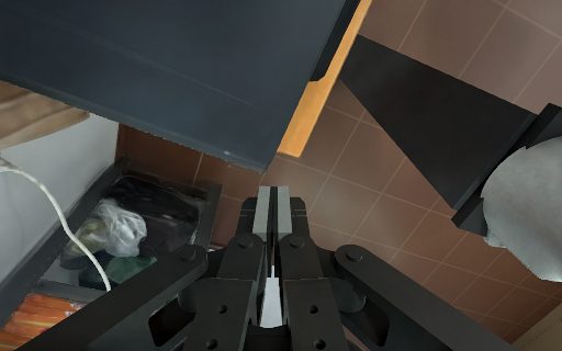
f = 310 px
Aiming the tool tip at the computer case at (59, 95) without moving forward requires 154 millimeters to the left and 29 millimeters up.
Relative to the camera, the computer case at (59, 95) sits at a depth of 218 millimeters.
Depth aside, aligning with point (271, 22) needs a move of 3 millimeters to the left and 76 millimeters up.
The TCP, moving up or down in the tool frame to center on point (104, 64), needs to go 51 millimeters up.
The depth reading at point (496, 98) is 386 millimeters.
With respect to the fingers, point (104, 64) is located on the left.
